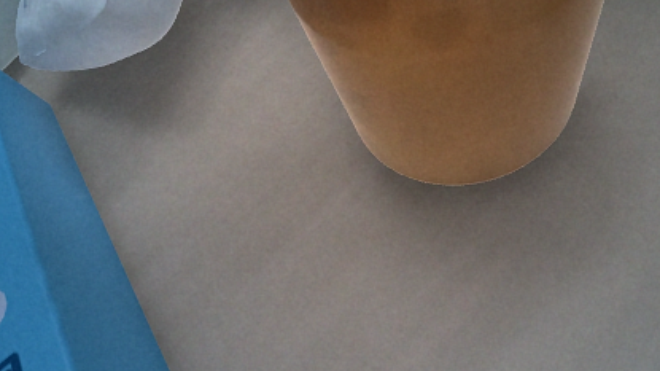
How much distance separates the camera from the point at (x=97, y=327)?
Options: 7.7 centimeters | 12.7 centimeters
12.7 centimeters
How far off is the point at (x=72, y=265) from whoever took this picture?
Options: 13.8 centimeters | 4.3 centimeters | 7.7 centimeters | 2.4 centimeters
13.8 centimeters
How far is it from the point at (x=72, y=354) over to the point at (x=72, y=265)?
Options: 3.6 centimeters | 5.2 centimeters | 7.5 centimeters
3.6 centimeters
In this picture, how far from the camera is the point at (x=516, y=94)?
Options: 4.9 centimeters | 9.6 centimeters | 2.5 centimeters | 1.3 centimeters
9.6 centimeters
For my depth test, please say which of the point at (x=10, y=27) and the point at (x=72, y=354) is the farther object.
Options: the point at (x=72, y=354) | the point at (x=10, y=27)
the point at (x=10, y=27)
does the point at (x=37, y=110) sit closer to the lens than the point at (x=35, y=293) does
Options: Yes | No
No
